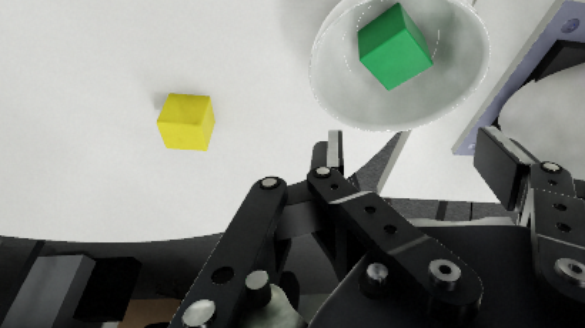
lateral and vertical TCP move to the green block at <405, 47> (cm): 3 right, then 2 up
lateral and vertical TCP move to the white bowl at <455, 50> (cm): 8 right, then 2 up
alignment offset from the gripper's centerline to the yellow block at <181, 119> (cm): 21 left, then 7 down
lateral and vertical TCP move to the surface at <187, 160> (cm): 26 left, then 17 down
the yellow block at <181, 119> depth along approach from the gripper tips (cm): 19
